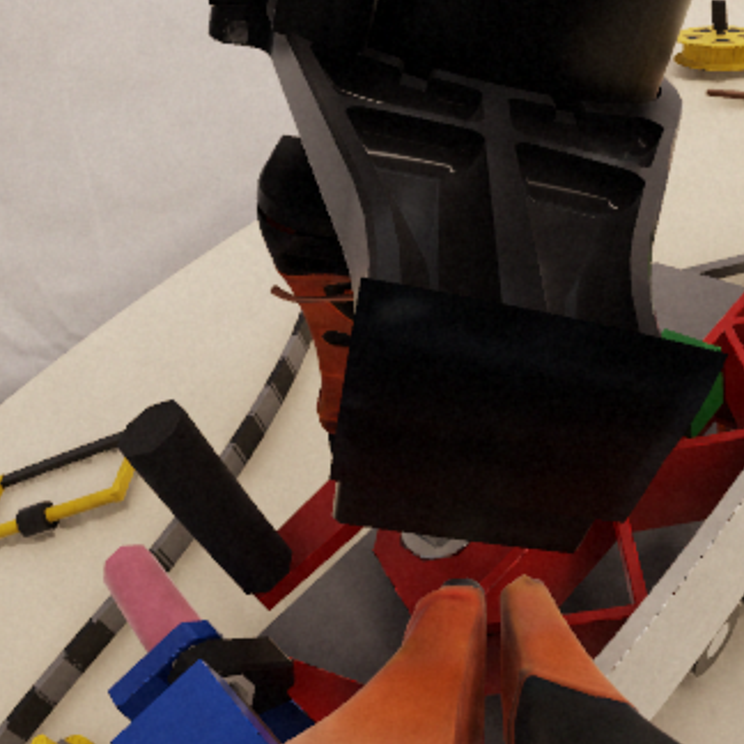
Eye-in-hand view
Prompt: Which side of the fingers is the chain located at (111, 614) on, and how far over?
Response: left: 14.4 cm

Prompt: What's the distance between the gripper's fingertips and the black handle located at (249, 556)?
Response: 5.2 cm

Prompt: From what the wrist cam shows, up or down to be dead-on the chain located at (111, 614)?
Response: down

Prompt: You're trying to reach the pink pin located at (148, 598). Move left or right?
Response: left

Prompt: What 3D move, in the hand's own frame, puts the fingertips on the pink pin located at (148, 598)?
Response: left: 7.6 cm, down: 1.1 cm, forward: 1.6 cm

